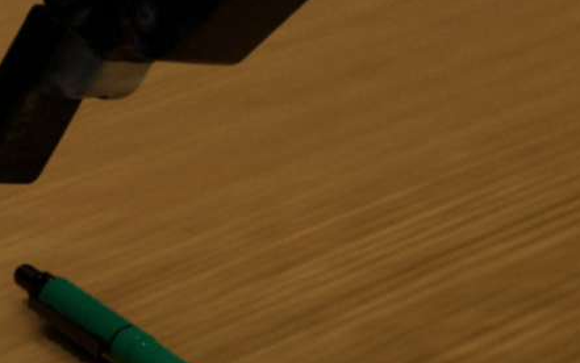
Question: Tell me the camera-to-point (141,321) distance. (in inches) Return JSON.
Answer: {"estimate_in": 28.3}

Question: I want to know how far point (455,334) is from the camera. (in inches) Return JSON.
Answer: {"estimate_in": 28.0}

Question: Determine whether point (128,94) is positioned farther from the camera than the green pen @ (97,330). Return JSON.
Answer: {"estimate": false}

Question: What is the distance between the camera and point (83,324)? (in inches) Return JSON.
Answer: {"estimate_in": 27.4}

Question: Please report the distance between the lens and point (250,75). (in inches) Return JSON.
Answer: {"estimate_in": 35.3}

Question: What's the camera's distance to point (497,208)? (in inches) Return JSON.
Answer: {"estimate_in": 31.2}

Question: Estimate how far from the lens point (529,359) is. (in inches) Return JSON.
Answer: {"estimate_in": 27.5}

